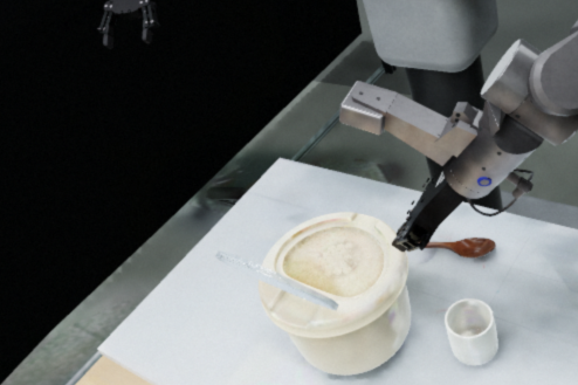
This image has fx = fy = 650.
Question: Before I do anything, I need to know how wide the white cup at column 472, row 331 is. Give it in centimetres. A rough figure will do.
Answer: Approximately 6cm.

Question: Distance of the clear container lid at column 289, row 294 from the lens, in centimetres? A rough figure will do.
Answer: About 84cm from the camera.

